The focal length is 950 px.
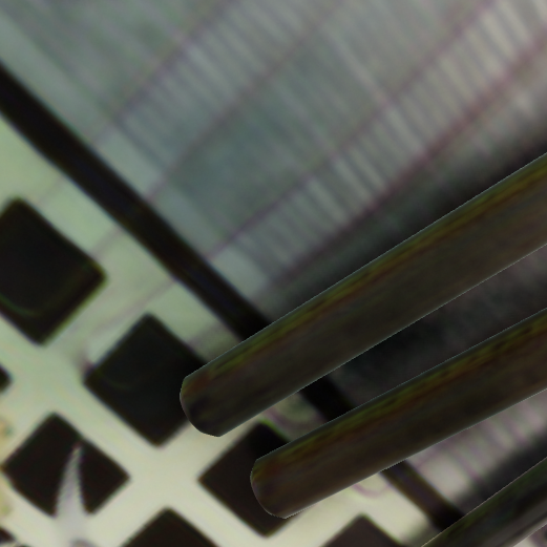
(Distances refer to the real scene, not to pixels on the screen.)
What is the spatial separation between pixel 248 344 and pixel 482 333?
0.031m

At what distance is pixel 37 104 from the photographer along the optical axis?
0.369 feet

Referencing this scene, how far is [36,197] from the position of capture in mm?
117

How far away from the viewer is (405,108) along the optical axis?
0.112m

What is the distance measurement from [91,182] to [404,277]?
39 mm

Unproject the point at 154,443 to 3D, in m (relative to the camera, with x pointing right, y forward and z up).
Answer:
(-0.016, 0.131, -0.023)

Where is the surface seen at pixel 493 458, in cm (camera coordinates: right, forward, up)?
(3.1, 13.1, -2.6)

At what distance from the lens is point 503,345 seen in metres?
0.115

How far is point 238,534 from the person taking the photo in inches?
5.36

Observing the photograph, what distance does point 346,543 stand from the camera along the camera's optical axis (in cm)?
13.7

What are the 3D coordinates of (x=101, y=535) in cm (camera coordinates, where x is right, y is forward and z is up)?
(-2.5, 13.7, -3.8)

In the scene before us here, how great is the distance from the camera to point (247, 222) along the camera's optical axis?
11.8 centimetres

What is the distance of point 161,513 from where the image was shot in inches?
5.33

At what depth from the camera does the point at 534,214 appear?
105mm

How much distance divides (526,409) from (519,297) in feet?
0.056
